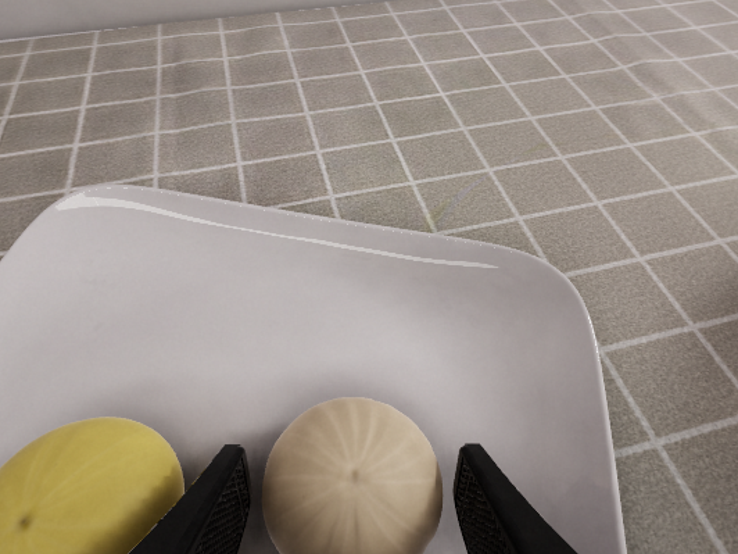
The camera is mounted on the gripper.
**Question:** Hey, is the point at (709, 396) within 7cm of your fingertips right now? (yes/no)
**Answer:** No.

